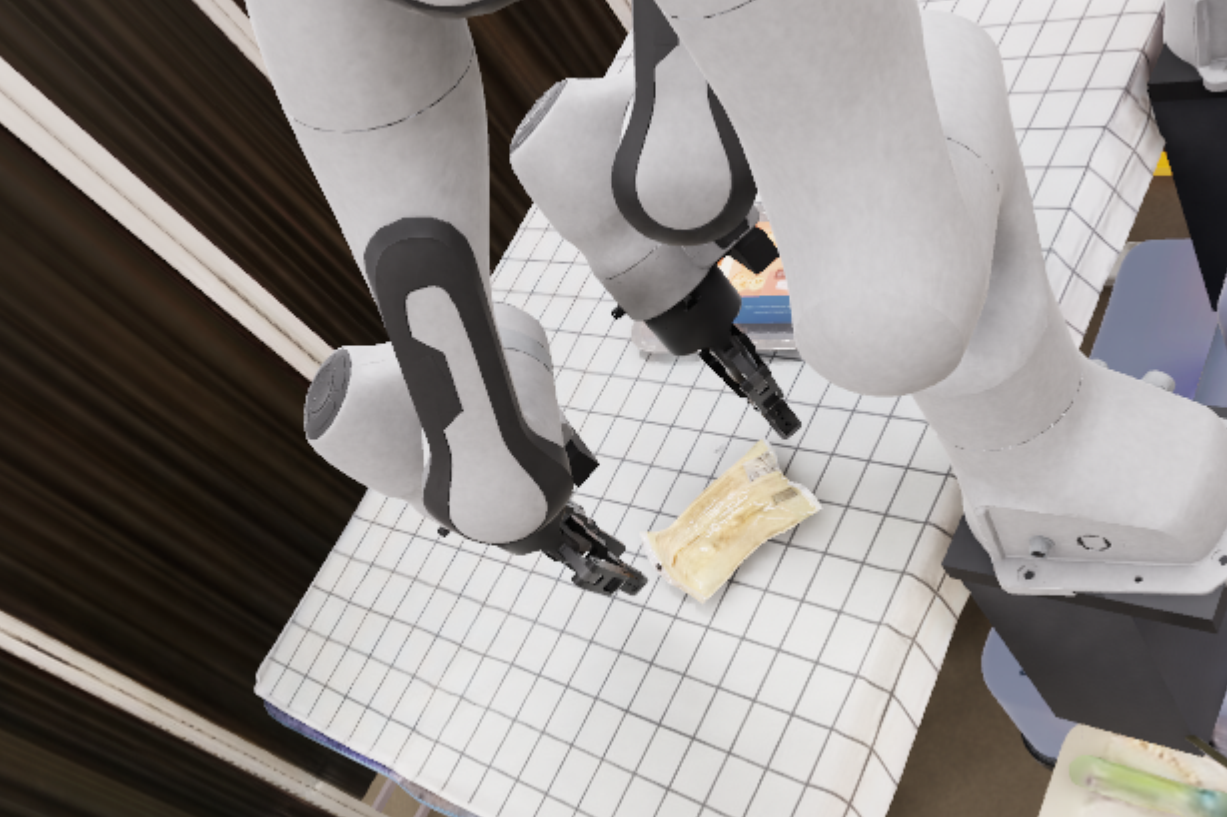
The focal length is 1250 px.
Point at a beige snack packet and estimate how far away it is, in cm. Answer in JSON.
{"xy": [704, 532], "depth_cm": 111.1}
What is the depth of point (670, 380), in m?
1.29
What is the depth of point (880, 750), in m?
0.99
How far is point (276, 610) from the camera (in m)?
1.84
